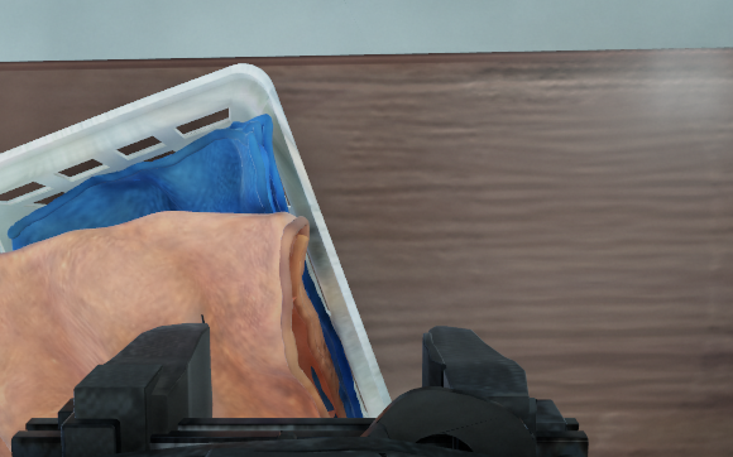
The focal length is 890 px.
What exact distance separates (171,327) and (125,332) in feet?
0.11

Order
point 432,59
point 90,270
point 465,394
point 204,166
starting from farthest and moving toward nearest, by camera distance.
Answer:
point 432,59
point 204,166
point 90,270
point 465,394

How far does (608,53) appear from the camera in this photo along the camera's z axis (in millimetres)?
284

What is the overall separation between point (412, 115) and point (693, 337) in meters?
0.12

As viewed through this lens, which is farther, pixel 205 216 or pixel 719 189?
pixel 719 189

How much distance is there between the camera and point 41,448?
15.2 cm

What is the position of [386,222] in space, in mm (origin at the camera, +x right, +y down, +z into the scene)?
(6, -2, 289)

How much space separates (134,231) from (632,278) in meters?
0.16

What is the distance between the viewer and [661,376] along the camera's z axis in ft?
0.97

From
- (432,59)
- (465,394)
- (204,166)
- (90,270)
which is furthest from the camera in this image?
(432,59)

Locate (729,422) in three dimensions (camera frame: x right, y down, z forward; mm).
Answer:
(121, 64, 297)

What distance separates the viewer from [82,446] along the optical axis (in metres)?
0.15

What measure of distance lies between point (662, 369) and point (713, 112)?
0.280 ft

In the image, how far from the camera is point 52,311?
0.730 feet

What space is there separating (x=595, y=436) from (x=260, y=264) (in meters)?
0.14

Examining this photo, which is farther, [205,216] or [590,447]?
[590,447]

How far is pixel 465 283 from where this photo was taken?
291 mm

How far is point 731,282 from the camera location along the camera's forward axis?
292 millimetres

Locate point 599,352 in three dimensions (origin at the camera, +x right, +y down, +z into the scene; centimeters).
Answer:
(7.7, 4.1, 29.4)

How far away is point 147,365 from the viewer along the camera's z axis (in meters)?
0.16

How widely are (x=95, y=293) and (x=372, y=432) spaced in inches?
3.99

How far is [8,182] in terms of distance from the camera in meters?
0.23

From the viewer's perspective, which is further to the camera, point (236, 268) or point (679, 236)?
point (679, 236)
